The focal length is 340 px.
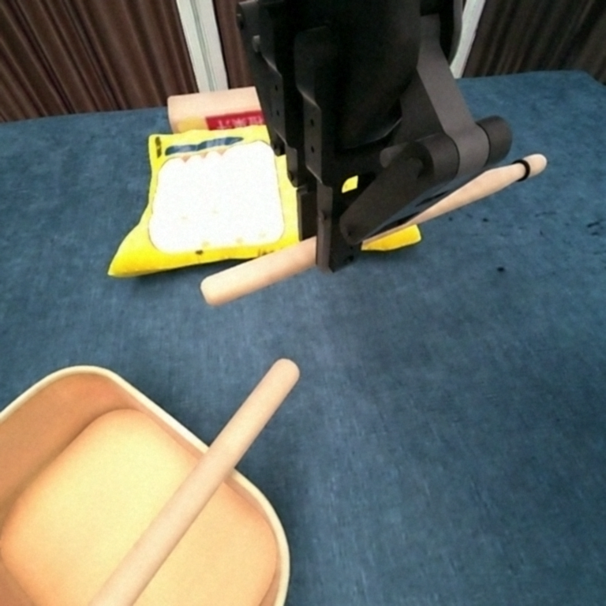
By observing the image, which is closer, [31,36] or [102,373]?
[102,373]

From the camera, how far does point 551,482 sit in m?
0.20

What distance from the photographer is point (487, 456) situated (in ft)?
0.69

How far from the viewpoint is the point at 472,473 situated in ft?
0.68

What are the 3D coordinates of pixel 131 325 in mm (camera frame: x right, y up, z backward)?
(-137, -18, -269)

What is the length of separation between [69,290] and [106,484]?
6.68 inches

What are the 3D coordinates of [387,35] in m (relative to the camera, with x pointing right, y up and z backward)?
(0.019, 0.060, -0.075)

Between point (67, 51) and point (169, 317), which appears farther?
point (67, 51)

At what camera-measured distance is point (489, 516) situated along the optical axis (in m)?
0.19

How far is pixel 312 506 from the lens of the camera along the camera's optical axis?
198 millimetres

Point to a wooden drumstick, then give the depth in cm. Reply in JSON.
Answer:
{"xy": [284, 268], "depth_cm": 17.1}

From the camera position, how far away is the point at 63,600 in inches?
6.84

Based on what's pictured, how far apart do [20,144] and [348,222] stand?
499mm

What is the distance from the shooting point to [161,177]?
1.027 feet

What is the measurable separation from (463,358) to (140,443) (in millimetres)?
230

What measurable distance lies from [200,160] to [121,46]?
0.39m

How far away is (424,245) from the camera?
0.31 m

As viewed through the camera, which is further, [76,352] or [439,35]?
[76,352]
